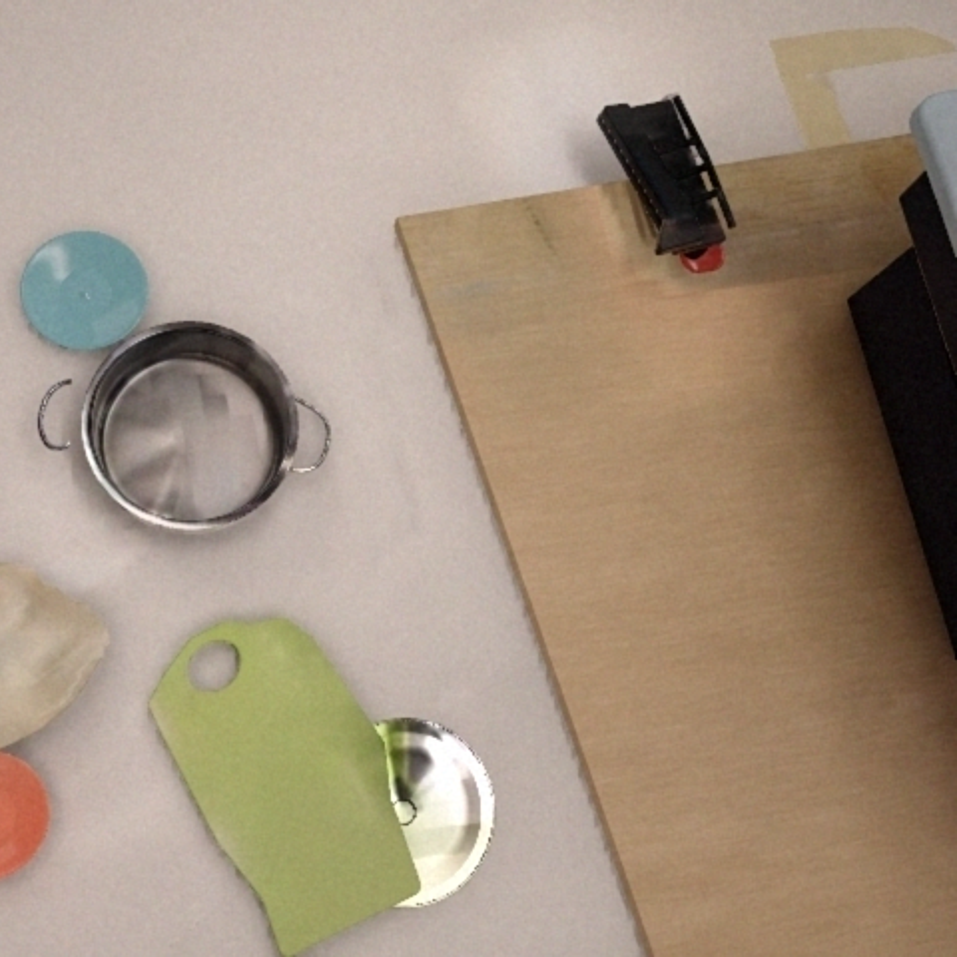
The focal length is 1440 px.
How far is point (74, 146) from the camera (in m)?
0.702
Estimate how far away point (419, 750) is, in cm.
64.6
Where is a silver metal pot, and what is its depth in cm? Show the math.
Position in the image: (154, 447)
Edges: (113, 499), (273, 356)
Size in pixels = sqrt((273 - 113)^2 + (499 - 356)^2) = 215 px
Actual size ≈ 9.7 cm
Distance = focal length * actual size / size in pixels = 1440 * 9.7 / 215 = 65.0 cm
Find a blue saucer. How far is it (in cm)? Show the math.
Position in the image: (82, 294)
Edges: (19, 291), (149, 291)
Size in pixels = 149 - 19 = 130 px
Actual size ≈ 6.1 cm
Distance = focal length * actual size / size in pixels = 1440 * 6.1 / 130 = 67.6 cm
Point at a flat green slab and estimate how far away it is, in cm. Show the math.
Position in the image: (339, 850)
Edges: (214, 626), (365, 918)
Size in pixels = sqrt((365 - 214)^2 + (918 - 626)^2) = 329 px
Actual size ≈ 14.3 cm
Distance = focal length * actual size / size in pixels = 1440 * 14.3 / 329 = 62.6 cm
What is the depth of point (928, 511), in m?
0.671
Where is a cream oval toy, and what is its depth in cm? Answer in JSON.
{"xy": [18, 637], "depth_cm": 63.2}
